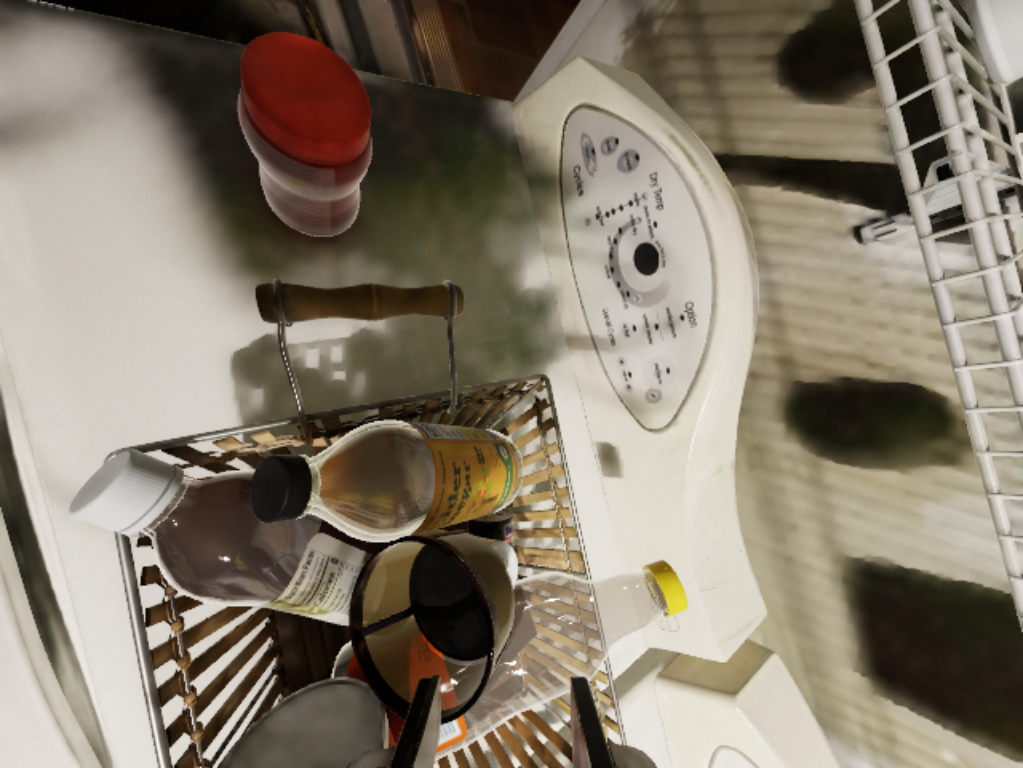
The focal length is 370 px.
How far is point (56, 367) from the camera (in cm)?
22.9
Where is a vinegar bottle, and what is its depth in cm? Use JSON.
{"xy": [362, 487], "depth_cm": 18.4}
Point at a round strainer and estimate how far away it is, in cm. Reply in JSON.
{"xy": [437, 567], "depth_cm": 24.7}
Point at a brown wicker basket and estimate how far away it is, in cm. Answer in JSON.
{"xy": [277, 308], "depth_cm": 18.2}
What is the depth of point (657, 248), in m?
0.38
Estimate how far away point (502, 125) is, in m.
0.43
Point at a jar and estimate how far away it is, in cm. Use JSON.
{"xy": [323, 194], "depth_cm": 24.7}
